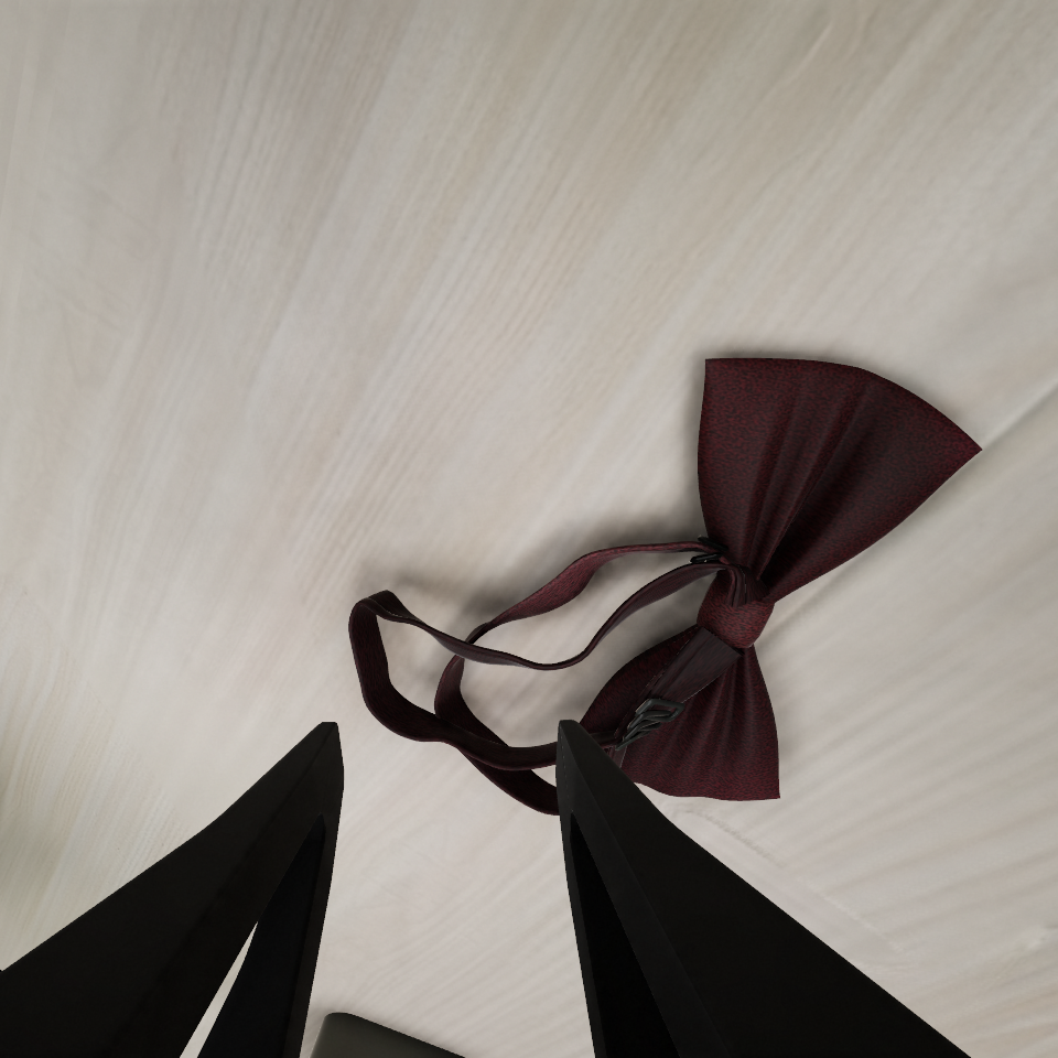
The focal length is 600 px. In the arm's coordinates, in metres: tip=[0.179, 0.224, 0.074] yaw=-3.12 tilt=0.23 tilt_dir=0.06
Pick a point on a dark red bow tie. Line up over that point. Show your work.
Dark red bow tie: at (805, 452)
Going straight down, the gripper lands at: (510, 564)
Error right in the picture ≈ 0.065 m
Error up in the picture ≈ 0.040 m
Picture right, in the arm's axes = (cos(yaw), sin(yaw)) = (cos(-3.12), sin(-3.12)) = (-1.000, -0.022)
Picture up, in the arm's axes = (-sin(yaw), cos(yaw)) = (0.022, -1.000)
Move = error right × picture right + error up × picture up = 0.065 × (-1.000, -0.022) + 0.040 × (0.022, -1.000) = (-0.064, -0.041) m
New position = tip + move = (0.179, 0.224) + (-0.064, -0.041) = (0.115, 0.183) m
Distance to move = √((-0.064)² + (-0.041)²) = 0.076 m
Lined up before the move (within 0.02 m)? 0.076 ≥ 0.02, so no
